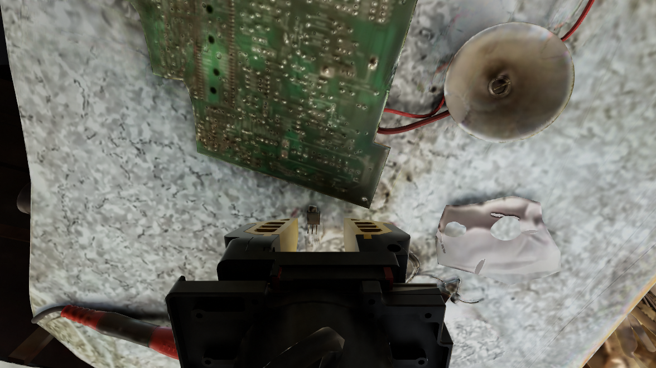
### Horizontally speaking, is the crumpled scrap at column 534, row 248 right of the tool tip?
Yes

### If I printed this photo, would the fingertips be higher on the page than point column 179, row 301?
Yes.

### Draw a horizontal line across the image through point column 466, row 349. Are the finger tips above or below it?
In the image, the finger tips are above point column 466, row 349.

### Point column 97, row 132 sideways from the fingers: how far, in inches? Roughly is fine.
Something like 5 in to the left.

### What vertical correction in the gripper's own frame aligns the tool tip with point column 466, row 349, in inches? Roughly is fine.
The gripper should go 5 in down.

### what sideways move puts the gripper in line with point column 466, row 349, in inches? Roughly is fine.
Estimate: 5 in to the right.

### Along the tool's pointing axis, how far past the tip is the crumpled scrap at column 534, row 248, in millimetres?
Approx. 6 mm.

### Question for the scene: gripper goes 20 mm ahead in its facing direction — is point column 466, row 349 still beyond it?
No

